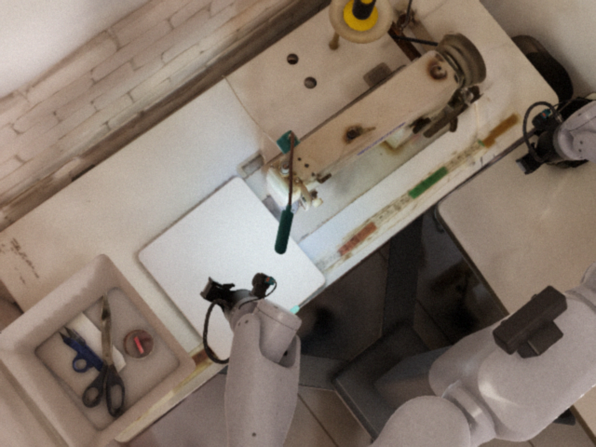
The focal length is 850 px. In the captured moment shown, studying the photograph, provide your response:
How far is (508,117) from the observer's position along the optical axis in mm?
1885

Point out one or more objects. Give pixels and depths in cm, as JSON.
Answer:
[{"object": "thread stand", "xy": [364, 35], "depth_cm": 168.9}, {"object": "round cup", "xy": [132, 352], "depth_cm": 171.2}, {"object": "large scissors", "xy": [107, 327], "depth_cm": 167.5}]

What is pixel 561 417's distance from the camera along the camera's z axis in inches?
92.81

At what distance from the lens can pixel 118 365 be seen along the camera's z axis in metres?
1.70

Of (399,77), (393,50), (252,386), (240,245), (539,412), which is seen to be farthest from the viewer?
(393,50)

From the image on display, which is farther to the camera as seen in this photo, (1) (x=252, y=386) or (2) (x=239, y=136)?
(2) (x=239, y=136)

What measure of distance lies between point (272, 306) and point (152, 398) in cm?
37.8

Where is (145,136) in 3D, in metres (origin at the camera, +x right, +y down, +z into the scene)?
(-0.325, -0.186, 1.813)

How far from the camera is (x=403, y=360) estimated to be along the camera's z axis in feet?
7.30

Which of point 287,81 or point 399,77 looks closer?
point 399,77

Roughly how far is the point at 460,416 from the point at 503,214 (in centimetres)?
75.2

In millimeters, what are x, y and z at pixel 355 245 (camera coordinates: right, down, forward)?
(121, 46, 1799)

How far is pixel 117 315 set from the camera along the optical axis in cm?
172.7

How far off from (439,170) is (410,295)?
639 mm

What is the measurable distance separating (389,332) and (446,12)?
895 millimetres

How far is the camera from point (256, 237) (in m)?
1.77

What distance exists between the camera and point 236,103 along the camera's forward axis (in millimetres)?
1845

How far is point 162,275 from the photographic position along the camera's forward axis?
5.715ft
